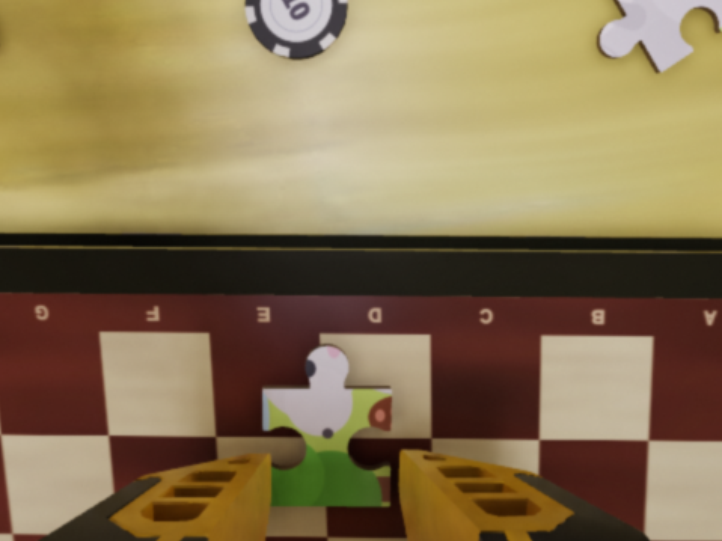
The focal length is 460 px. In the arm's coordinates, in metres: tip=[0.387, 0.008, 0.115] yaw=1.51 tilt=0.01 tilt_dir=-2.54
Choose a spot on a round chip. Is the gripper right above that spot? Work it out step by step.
Round chip: pixel (303, 27)
Spot straight below the gripper: (335, 436)
Offset right in the picture ≈ -0.012 m
Offset up in the picture ≈ 0.142 m
Picture right, in the arm's axes = (cos(yaw), sin(yaw)) = (cos(1.51), sin(1.51)) = (0.061, 0.998)
Picture up, in the arm's axes = (-sin(yaw), cos(yaw)) = (-0.998, 0.061)
Move = offset right × picture right + offset up × picture up = -0.012 × (0.061, 0.998) + 0.142 × (-0.998, 0.061) = (-0.142, -0.003) m
Target = tip + move = (0.387, 0.008) + (-0.142, -0.003) = (0.245, 0.005) m
Distance to move = √((-0.142)² + (-0.003)²) = 0.142 m
Lined up (within 0.02 m)? 0.142 ≥ 0.02, so no
